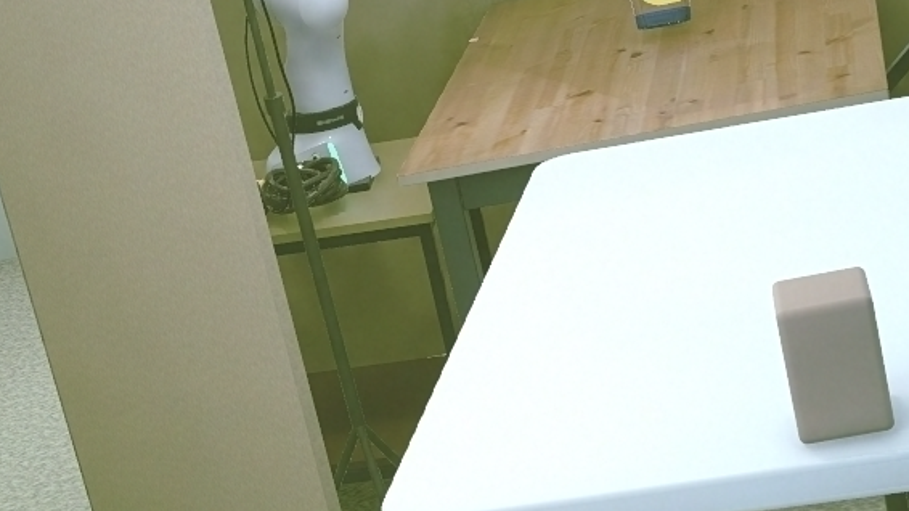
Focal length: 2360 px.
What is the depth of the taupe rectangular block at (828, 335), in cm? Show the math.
Actual span ≈ 15.8 cm
Endpoints: (817, 273), (847, 436)
Span in pixels = √((847 - 817)² + (436 - 273)²) = 166 px
Depth = focal length × actual span / span in pixels = 2360 × 15.8 / 166 = 224.6 cm
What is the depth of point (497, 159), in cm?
352.9
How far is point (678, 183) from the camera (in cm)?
312.0
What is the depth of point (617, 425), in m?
2.366
